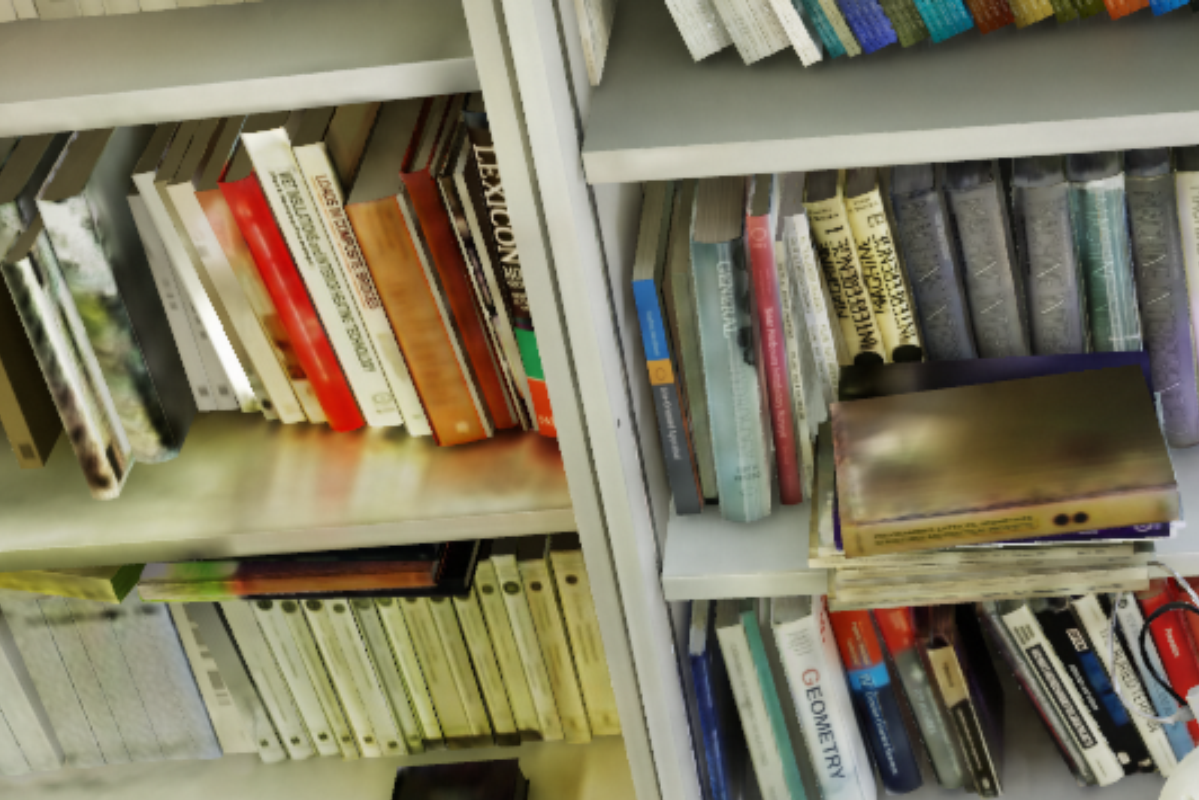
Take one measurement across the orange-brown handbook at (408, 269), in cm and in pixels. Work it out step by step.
Physical size ~ 26.9 cm
Opposite edges: (376, 116), (446, 445)
Apparent size = sqrt((446 - 376)**2 + (445 - 116)**2) = 336 px
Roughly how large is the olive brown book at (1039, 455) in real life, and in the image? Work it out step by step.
Physical size ~ 23.5 cm
Opposite edges: (836, 479), (1165, 441)
Apparent size = sqrt((1165 - 836)**2 + (479 - 441)**2) = 331 px
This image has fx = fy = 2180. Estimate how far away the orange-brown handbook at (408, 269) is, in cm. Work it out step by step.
Distance from the camera = focal length * physical size / apparent size = 2180 * 26.9 / 336 = 174.5 cm
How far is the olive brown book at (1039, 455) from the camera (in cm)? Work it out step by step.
Distance from the camera = focal length * physical size / apparent size = 2180 * 23.5 / 331 = 154.8 cm
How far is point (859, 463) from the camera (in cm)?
158.4
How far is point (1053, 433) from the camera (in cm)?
157.7
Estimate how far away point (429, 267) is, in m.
1.672
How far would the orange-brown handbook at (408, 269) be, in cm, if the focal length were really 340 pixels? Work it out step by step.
Distance from the camera = focal length * physical size / apparent size = 340 * 26.9 / 336 = 27.2 cm
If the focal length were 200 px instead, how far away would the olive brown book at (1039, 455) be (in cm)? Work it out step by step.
Distance from the camera = focal length * physical size / apparent size = 200 * 23.5 / 331 = 14.2 cm
